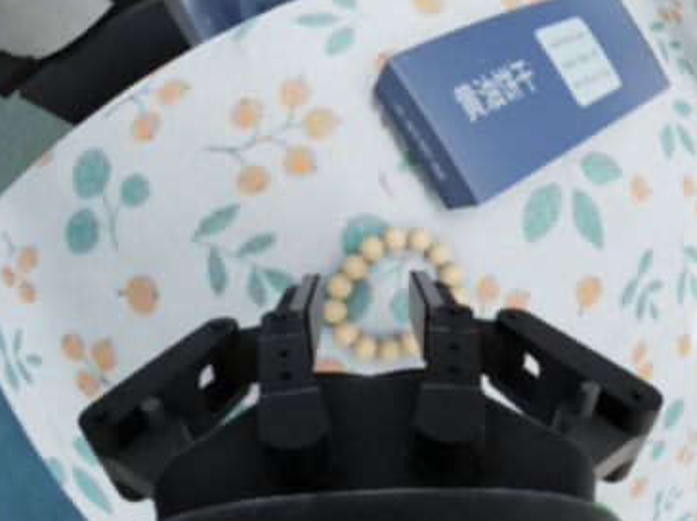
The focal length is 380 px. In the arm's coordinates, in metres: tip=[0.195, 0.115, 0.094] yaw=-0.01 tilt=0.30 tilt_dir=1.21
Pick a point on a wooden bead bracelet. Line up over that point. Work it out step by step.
Wooden bead bracelet: pixel (373, 247)
Going straight down, the gripper lands at: (353, 283)
Offset right in the picture: about 0.011 m
Offset up in the picture: about 0.021 m
Picture right, in the arm's axes = (cos(yaw), sin(yaw)) = (cos(-0.01), sin(-0.01)) = (1.000, -0.010)
Picture up, in the arm's axes = (-sin(yaw), cos(yaw)) = (0.010, 1.000)
Move = offset right * picture right + offset up * picture up = 0.011 * (1.000, -0.010) + 0.021 * (0.010, 1.000) = (0.011, 0.021) m
Target = tip + move = (0.195, 0.115) + (0.011, 0.021) = (0.206, 0.136) m
Distance to move = sqrt(0.011^2 + 0.021^2) = 0.024 m
Lined up already (within 0.02 m)? 0.024 >= 0.02, so no
